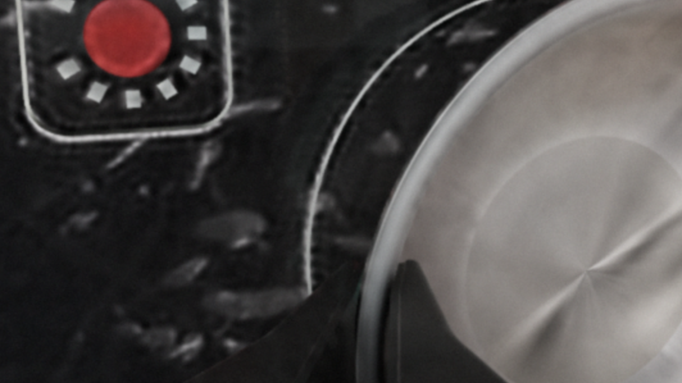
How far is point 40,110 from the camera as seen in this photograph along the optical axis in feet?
0.415

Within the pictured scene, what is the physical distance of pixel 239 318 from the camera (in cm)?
13.9

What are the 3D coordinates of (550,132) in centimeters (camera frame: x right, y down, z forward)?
(3.4, -0.9, 13.1)

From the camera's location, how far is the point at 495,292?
0.136m

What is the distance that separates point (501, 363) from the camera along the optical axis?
0.455ft

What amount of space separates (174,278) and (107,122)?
0.026m

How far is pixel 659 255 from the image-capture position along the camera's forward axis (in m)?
0.142

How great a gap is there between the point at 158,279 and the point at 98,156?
2.1cm

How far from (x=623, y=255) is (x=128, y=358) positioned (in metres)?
0.083

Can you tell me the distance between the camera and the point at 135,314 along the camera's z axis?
5.32 inches

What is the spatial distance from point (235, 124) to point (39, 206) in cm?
3.0

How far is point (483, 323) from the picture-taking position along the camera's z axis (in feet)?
0.447

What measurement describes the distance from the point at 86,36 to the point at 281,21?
28 millimetres

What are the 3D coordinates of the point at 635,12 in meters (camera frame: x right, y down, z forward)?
(0.040, -0.025, 0.108)

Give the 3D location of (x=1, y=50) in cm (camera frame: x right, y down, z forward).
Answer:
(-4.7, -2.0, 12.4)

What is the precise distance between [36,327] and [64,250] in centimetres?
1.2

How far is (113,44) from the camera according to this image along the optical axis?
123 millimetres

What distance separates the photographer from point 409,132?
140 mm
